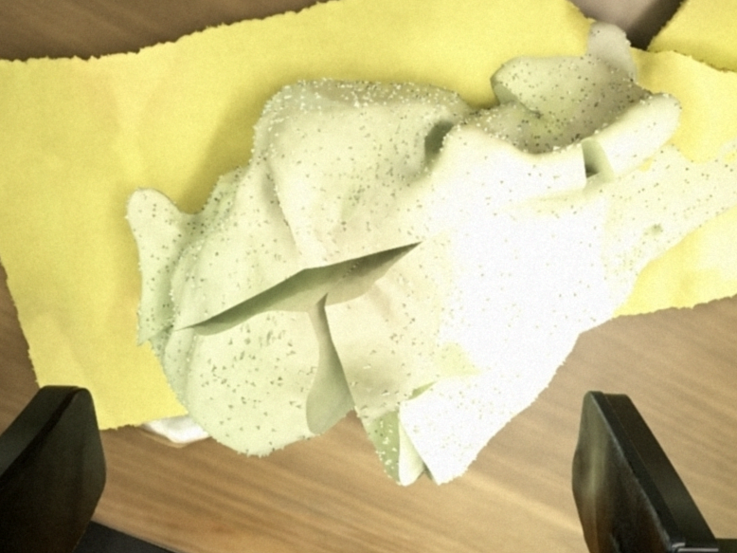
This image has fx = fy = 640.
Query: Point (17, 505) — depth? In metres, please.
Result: The camera is 0.090 m from point (17, 505).
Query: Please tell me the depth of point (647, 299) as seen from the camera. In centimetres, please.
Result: The camera is 28.1 cm from point (647, 299).
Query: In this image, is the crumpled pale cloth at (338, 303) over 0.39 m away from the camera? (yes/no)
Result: No.
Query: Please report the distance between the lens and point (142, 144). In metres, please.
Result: About 0.251 m.
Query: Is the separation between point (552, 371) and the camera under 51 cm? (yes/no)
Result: Yes.
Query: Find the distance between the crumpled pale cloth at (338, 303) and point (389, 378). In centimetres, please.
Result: It comes to 2.5 cm.
